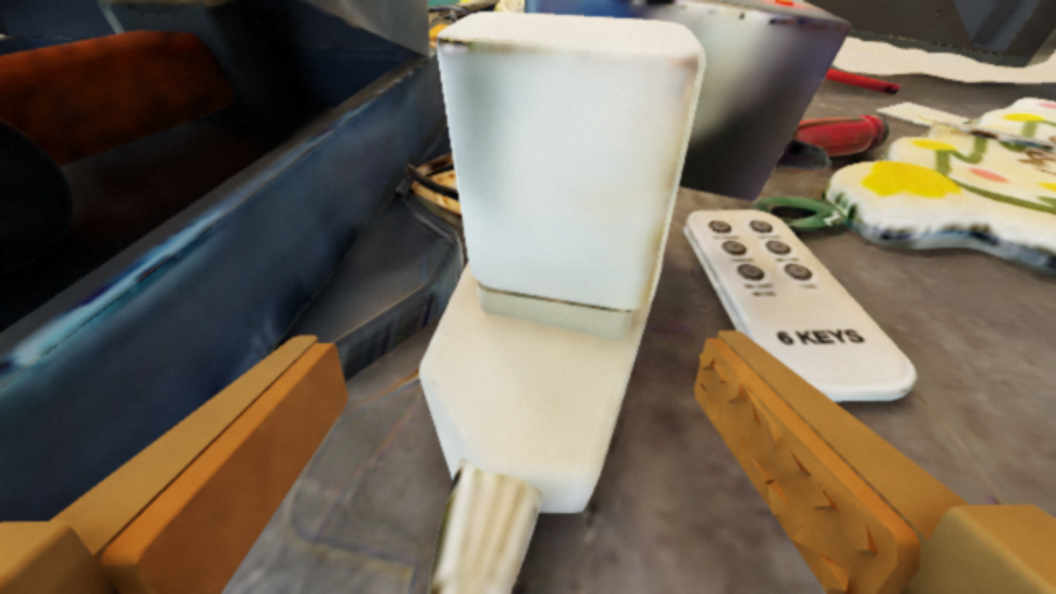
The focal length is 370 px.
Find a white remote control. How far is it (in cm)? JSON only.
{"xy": [835, 337], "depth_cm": 10.0}
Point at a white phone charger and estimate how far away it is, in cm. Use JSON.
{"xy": [604, 99], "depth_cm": 4.7}
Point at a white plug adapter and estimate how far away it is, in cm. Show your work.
Location: (543, 411)
Edge pixels: (430, 413), (603, 465)
Apparent size = √((603 - 430)² + (465 - 413)²) = 181 px
Physical size ≈ 3.4 cm
Depth = focal length · physical size / apparent size = 370 · 3.4 / 181 = 7.0 cm
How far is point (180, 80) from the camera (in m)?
0.146
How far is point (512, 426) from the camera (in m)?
0.066
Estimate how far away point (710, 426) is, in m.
0.089
